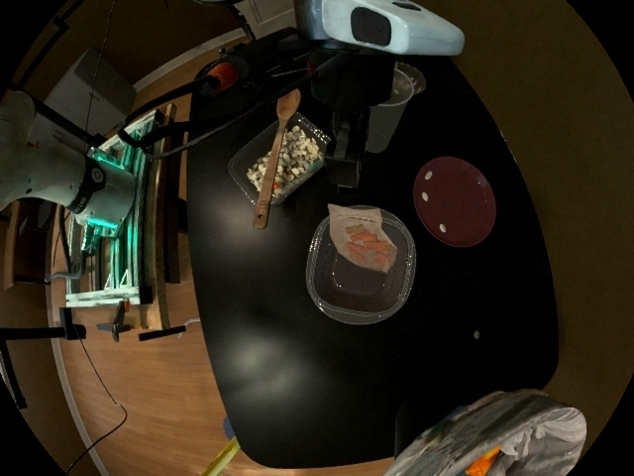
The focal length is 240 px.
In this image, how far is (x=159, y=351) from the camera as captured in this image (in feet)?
3.817

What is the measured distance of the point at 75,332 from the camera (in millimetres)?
449

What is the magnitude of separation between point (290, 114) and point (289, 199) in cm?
17.1

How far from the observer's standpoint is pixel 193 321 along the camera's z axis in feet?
3.835

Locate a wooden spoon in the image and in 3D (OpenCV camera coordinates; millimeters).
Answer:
(288, 109), at (-56, -253, 419)

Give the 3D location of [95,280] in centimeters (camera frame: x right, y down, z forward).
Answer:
(-56.3, 10.7, 41.0)

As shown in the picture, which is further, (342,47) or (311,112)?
(311,112)

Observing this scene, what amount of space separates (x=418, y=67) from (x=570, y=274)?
2.085 ft

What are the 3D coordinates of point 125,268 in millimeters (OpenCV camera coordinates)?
(-445, 70, 422)

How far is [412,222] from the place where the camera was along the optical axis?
424 mm

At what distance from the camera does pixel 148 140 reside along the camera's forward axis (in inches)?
5.55

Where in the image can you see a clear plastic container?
[324, 278]

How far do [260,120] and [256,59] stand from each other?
1.419 ft

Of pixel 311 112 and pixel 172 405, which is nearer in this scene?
pixel 311 112

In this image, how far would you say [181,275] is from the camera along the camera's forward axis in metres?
1.231

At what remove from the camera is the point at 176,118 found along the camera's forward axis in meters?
1.497

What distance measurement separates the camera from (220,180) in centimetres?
49.8

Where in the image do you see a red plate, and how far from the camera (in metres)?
(467, 217), 0.405 metres

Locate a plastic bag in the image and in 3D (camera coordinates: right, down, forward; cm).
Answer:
[359,231], at (6.3, -1.0, 34.9)

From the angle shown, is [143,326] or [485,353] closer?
[485,353]

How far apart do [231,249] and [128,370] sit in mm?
1709
